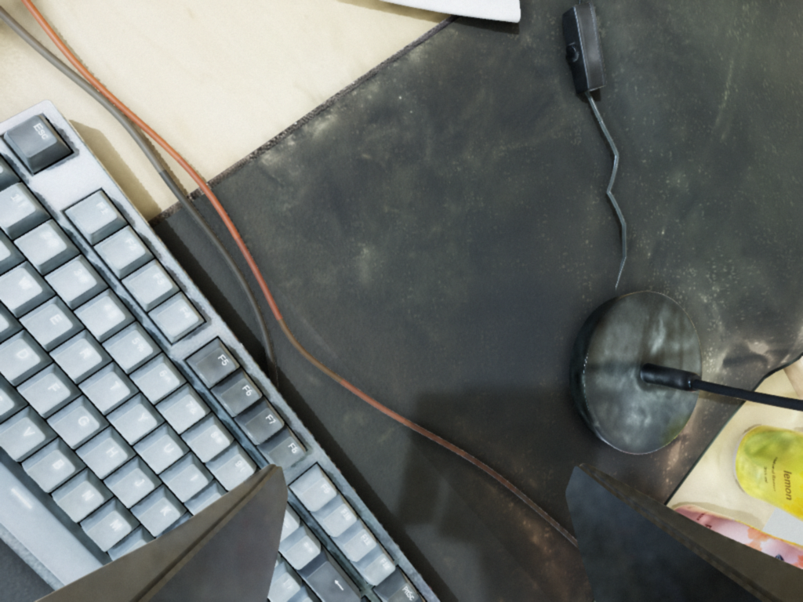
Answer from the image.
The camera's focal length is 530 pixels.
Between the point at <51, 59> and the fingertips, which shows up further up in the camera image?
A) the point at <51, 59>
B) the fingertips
A) the point at <51, 59>
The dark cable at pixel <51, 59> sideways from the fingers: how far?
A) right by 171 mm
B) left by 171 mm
B) left by 171 mm
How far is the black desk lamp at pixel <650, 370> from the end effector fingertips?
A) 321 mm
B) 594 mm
A) 321 mm
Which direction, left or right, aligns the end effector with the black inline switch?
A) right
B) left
A) right
